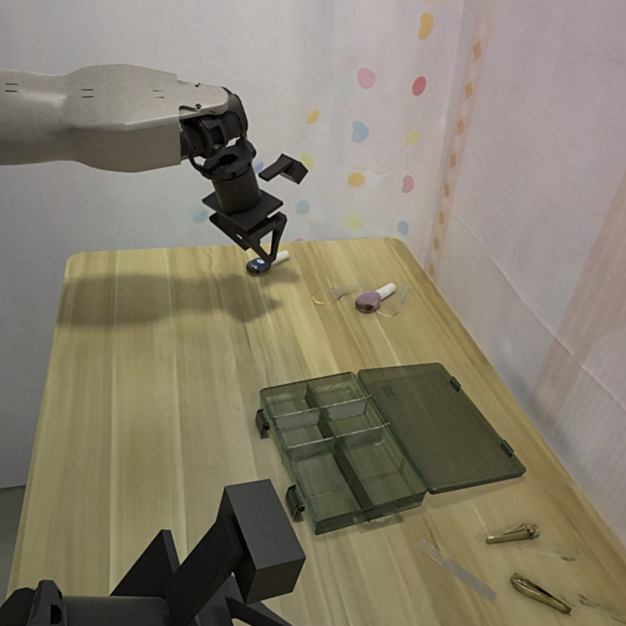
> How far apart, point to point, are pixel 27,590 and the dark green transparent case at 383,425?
~485 millimeters
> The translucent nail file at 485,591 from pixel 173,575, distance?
They're about 399 millimeters apart.
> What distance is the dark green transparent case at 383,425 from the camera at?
About 682 millimeters from the camera.
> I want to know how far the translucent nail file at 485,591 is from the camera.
Roughly 553 millimeters.
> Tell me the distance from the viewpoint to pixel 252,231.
I'd say 759 millimeters.
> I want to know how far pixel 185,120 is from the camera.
About 671 millimeters from the camera.
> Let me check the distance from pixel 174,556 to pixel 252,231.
Roughly 521 millimeters.
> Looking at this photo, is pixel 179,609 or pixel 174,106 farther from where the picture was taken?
Pixel 174,106, it's more distant.
